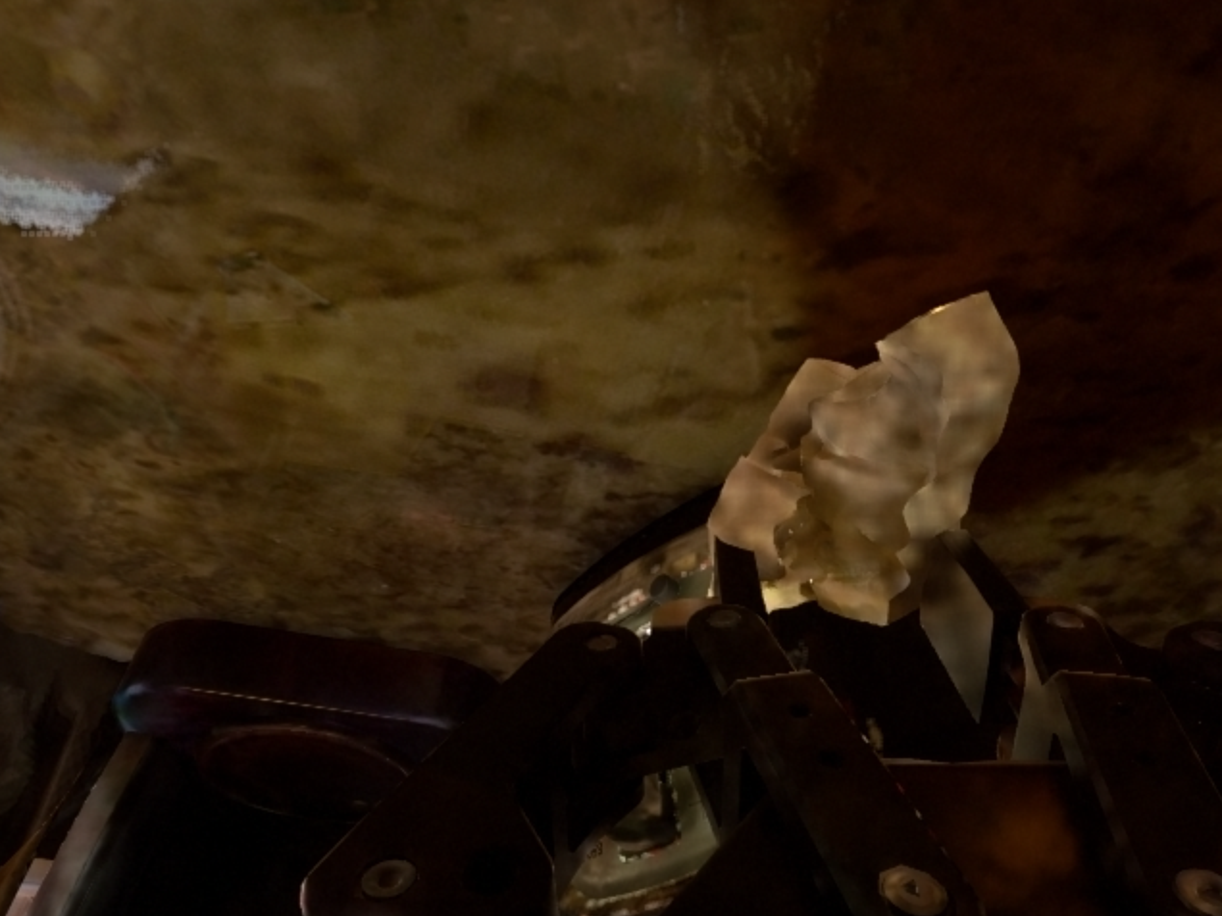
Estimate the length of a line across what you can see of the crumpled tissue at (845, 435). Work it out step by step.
Real size ~ 4.3 cm
Edge pixels: (779, 402), (969, 499)
Size in the image = sqrt((969 - 779)**2 + (499 - 402)**2) = 213 px
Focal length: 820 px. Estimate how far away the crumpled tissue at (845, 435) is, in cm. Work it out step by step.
Distance = focal length * real size / size in the image = 820 * 4.3 / 213 = 16.6 cm
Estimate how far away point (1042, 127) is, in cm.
23.6
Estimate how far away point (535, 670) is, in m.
0.111
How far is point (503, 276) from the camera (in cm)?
27.9
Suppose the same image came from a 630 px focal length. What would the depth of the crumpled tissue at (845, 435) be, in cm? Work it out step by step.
Distance = focal length * real size / size in the image = 630 * 4.3 / 213 = 12.7 cm
